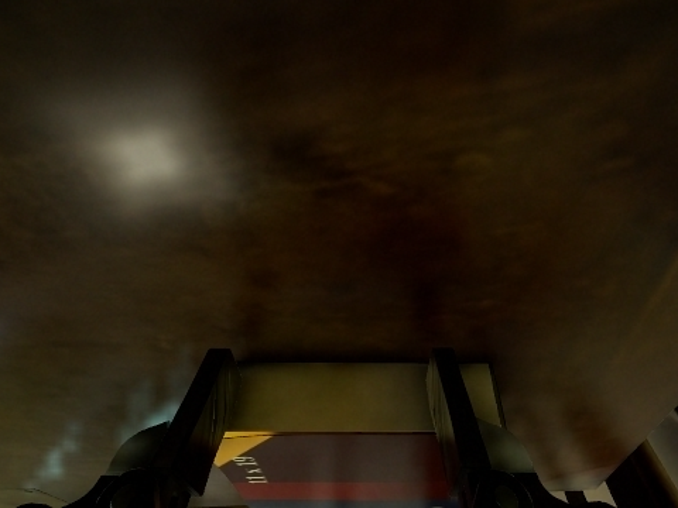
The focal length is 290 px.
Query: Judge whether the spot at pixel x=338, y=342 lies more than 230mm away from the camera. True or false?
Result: false
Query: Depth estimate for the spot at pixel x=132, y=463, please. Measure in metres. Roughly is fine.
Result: Close to 0.08m.
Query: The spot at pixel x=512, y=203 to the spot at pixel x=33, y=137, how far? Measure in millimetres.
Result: I get 122mm.
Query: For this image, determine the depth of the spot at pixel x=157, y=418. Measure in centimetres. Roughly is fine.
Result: Its depth is about 17cm.
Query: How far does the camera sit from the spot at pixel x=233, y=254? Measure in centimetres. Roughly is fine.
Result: Its depth is about 9cm.
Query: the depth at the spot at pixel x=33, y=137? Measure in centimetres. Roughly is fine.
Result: Close to 8cm.
